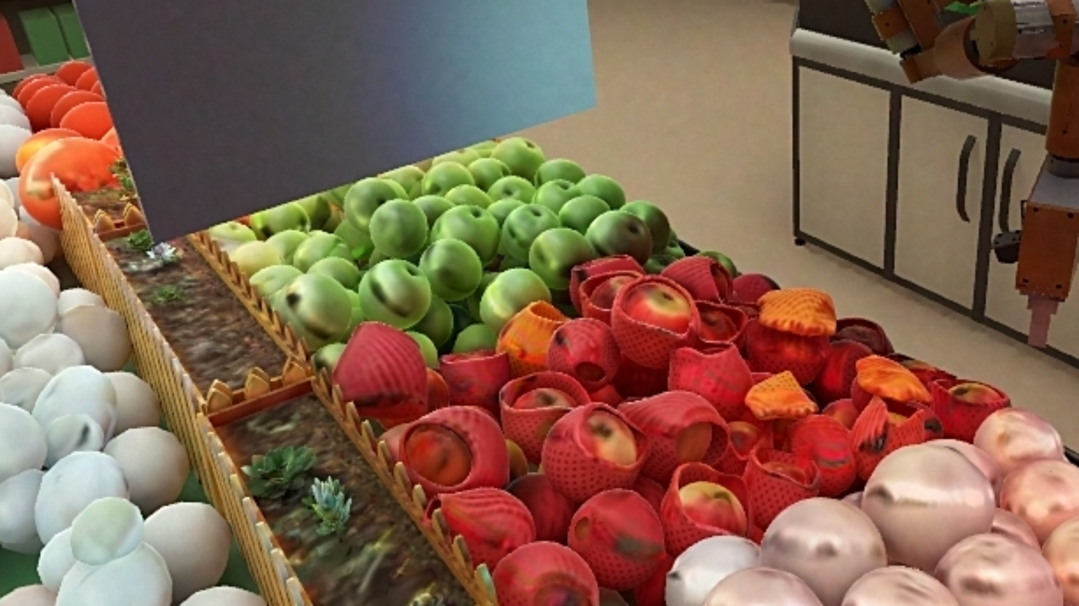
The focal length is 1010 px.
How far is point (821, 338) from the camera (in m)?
1.082
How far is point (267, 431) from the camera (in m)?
0.918
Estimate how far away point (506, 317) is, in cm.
112.9
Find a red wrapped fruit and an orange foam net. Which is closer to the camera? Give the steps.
Red wrapped fruit: pixel (392, 369), depth ≈ 91.7 cm
Orange foam net: pixel (803, 317), depth ≈ 104.1 cm
Depths: 91.7 < 104.1
Closer to the camera: red wrapped fruit
